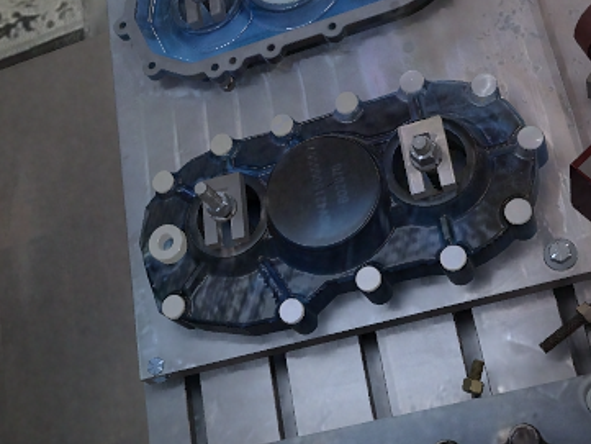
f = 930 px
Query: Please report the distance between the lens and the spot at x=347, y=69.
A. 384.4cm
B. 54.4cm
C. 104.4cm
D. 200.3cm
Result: C
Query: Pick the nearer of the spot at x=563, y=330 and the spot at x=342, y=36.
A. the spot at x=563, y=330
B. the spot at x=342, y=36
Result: A
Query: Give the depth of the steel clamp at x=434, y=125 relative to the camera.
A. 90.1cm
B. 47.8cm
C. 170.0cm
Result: A
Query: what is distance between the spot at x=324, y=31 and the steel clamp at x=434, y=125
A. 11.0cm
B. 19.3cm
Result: B
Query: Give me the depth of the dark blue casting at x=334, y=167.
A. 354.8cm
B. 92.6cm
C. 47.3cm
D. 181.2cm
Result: B
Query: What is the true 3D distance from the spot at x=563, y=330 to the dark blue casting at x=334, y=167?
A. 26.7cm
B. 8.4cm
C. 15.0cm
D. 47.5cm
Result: A
